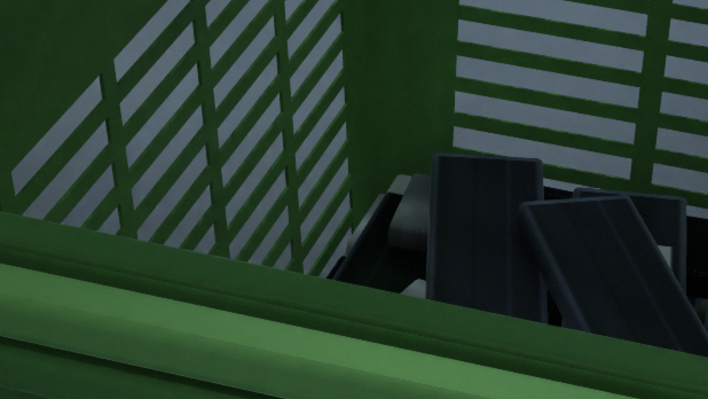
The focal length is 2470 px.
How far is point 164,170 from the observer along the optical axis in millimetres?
828

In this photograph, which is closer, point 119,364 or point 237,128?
point 119,364

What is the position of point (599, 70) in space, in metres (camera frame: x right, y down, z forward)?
(0.072, -0.038, 0.727)

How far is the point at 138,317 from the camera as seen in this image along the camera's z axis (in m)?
0.371

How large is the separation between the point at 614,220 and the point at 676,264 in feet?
0.067

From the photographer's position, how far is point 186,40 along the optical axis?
91.1 cm

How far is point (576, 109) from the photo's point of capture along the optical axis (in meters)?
0.733

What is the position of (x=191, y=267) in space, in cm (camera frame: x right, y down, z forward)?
(-2.5, 1.1, 38.2)

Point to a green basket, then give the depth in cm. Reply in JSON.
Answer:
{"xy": [79, 311], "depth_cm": 37.3}

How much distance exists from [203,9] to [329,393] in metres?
0.258

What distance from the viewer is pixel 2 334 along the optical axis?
0.379 metres

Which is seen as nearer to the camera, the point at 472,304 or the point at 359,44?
the point at 472,304

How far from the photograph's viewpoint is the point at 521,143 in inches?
33.60

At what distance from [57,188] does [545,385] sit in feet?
1.553

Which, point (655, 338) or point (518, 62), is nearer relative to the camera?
point (655, 338)

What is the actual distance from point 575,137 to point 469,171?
0.163 feet

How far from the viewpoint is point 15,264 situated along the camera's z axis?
1.271 feet

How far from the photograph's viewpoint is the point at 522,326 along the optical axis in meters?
0.371
